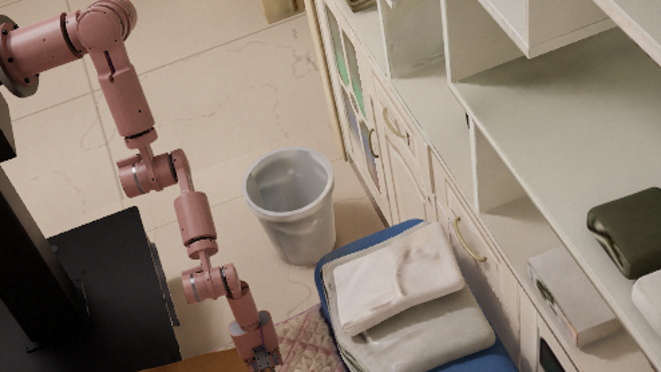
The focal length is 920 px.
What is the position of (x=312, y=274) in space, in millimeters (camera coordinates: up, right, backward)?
(-266, -54, -2728)

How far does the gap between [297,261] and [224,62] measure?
42.01 inches

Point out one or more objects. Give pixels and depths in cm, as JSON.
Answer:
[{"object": "white folded cloth", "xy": [403, 270], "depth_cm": 180.5}, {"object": "cabinet drawer", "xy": [467, 234], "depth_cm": 187.7}, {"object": "cabinet door", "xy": [344, 51], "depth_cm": 242.7}, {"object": "grey waste bin", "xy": [289, 221], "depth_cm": 254.3}]

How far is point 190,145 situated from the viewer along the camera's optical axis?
3199 millimetres

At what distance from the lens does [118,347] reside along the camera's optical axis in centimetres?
225.1

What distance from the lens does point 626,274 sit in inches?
49.02

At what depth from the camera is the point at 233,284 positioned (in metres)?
1.70

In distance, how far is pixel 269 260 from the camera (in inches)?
109.91

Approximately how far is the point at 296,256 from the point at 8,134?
106.1 centimetres

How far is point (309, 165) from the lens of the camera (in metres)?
2.72

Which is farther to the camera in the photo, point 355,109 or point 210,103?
point 210,103

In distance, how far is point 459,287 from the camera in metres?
1.76

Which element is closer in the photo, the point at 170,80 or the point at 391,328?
the point at 391,328

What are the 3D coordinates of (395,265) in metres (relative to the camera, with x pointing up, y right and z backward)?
(-0.158, 0.129, -1.823)

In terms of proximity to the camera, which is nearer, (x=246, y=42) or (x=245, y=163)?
(x=245, y=163)

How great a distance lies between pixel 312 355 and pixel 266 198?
84.4 centimetres

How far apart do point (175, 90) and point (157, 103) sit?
9.0 centimetres

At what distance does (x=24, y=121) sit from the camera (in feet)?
11.29
